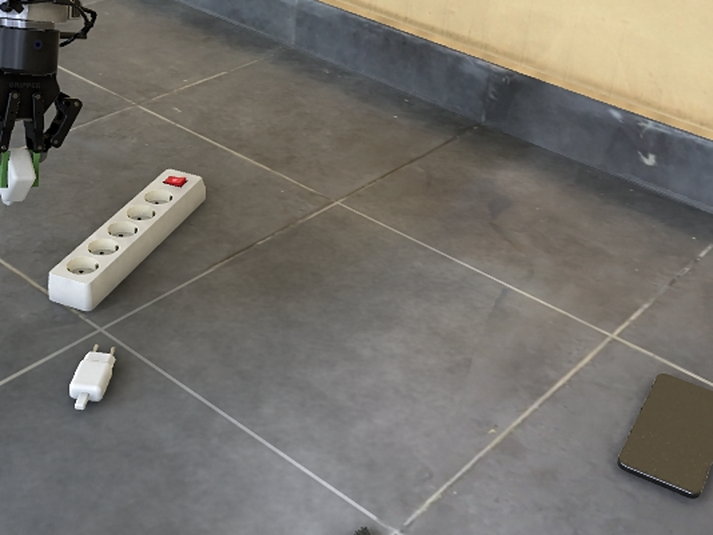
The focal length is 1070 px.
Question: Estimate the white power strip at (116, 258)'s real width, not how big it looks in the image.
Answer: Approx. 6.4 cm

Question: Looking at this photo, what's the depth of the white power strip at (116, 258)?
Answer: Approx. 121.7 cm

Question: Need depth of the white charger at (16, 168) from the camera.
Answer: Approx. 114.7 cm

